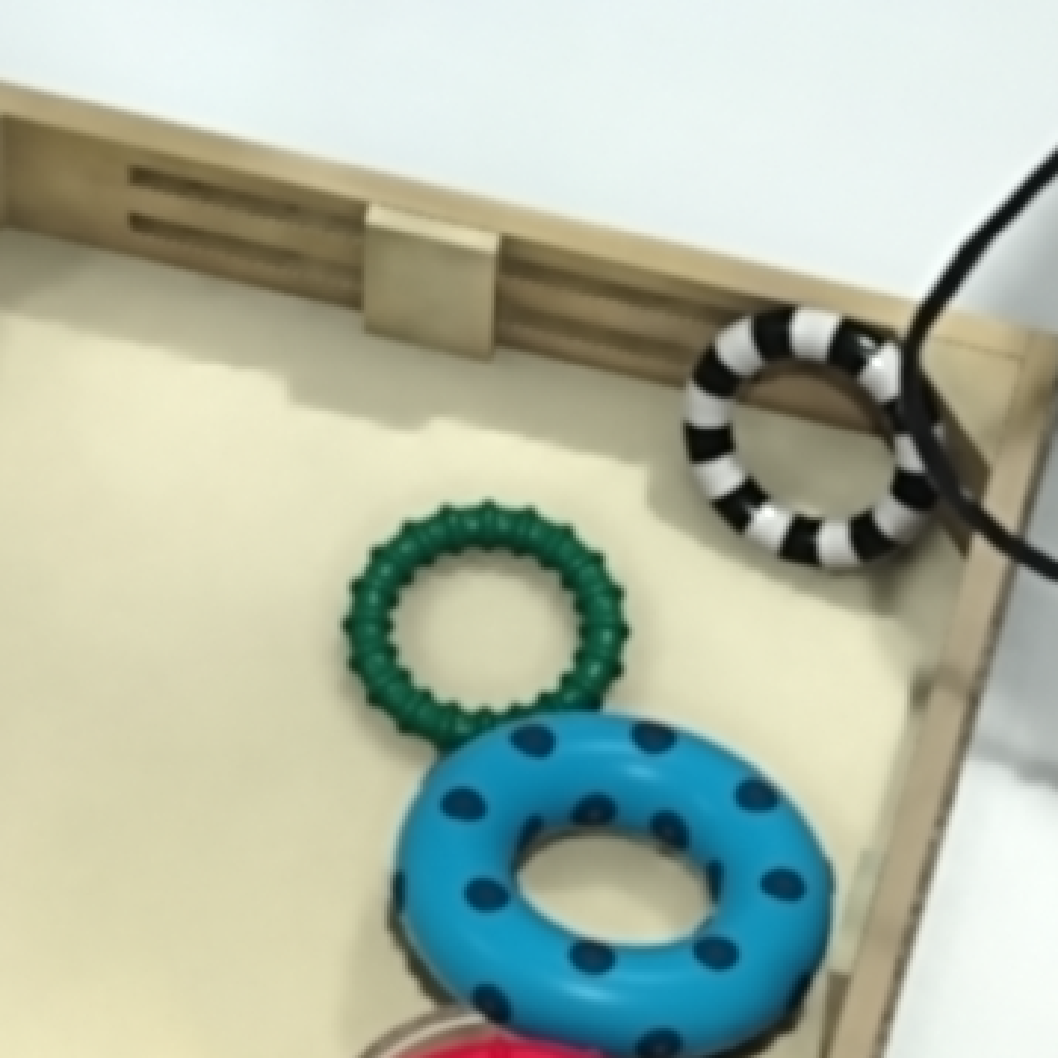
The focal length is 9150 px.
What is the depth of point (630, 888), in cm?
197.4
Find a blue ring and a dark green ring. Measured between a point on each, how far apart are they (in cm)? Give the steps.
Blue ring: at (456, 876), depth: about 192.4 cm
Dark green ring: at (560, 554), depth: about 200.2 cm
Gap in the image plane: about 7.2 cm
Depth gap = 200.2 - 192.4 = 7.8 cm
Distance = sqrt(gap in the image plane^2 + depth gap^2) = sqrt(7.2^2 + 7.8^2) = 10.6 cm
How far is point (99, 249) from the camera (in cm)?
204.8
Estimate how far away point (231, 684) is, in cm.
199.5
